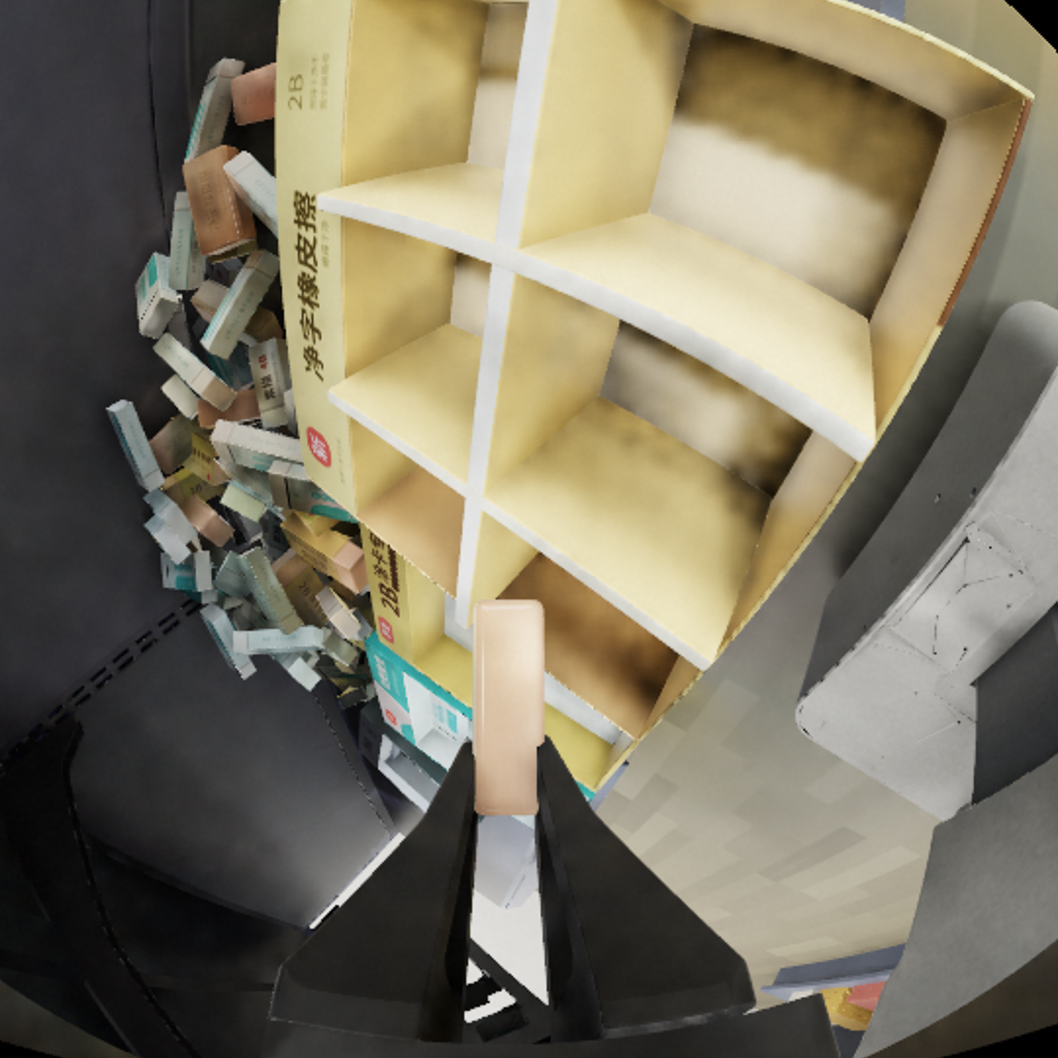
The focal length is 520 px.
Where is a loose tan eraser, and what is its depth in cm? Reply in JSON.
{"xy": [496, 753], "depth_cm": 10.9}
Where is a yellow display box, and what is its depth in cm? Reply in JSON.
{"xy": [872, 173], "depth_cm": 6.7}
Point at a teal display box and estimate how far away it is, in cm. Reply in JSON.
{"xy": [408, 692], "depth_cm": 32.3}
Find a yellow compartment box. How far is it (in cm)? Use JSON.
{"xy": [565, 298], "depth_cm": 9.7}
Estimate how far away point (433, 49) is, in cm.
8.6
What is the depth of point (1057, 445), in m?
0.202
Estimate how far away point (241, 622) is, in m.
0.354
